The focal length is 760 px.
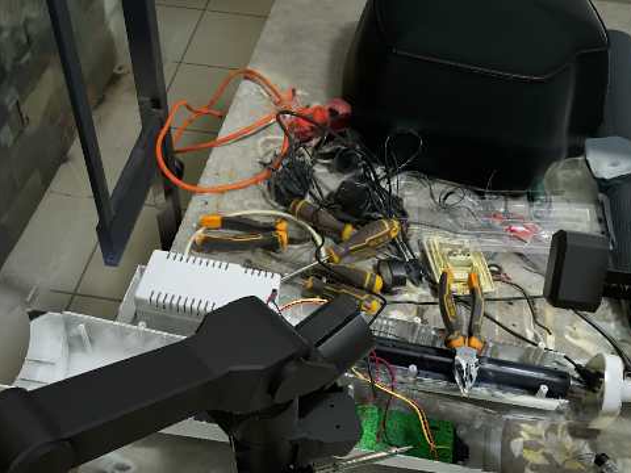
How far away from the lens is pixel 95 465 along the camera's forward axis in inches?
32.66

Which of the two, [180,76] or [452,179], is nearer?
[452,179]

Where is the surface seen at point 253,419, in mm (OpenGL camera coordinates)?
(-47, -139, -578)

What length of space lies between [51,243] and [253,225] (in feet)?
3.67

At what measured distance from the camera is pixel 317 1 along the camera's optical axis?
1.48 metres

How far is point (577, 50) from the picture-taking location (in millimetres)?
1072

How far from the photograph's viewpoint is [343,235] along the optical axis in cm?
104.6

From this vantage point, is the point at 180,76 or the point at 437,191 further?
the point at 180,76

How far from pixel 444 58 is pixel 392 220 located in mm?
234

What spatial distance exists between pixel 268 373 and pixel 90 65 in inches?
78.48

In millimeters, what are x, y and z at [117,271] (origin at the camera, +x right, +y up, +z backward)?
(-502, -88, -1938)

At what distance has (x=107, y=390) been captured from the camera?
0.45 metres

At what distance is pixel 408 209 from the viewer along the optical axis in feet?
3.65

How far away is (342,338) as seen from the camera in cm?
61.5

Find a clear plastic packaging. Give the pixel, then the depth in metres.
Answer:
(559, 214), 1.066 metres

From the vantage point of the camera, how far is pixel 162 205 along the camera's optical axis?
1256 mm

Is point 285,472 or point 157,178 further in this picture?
point 157,178

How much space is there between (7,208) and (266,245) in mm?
1115

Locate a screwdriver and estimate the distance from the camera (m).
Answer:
(362,243), 1.008 m
